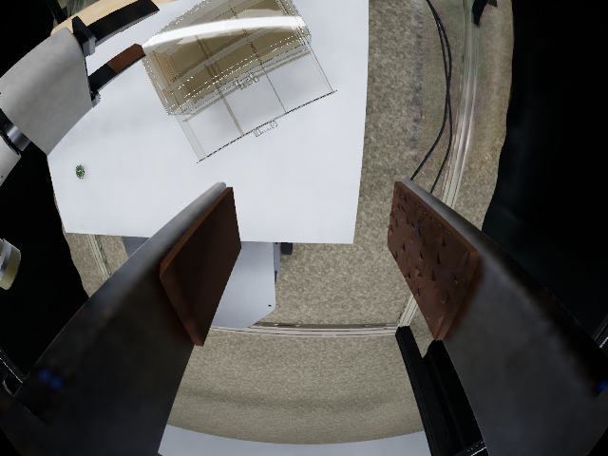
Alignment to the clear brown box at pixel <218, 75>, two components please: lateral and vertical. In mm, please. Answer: 121 mm left and 95 mm up
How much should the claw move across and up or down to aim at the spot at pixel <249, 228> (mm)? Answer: 114 mm left and 184 mm down
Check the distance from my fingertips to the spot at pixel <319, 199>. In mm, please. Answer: About 383 mm
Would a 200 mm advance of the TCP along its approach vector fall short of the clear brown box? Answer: Yes
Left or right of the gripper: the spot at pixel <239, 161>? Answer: Left
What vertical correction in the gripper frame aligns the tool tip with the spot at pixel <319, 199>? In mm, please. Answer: 125 mm down
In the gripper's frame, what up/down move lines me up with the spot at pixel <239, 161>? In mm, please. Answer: 48 mm down
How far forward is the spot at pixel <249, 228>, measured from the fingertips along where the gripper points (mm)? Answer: About 360 mm
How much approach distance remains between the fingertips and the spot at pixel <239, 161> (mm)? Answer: About 362 mm
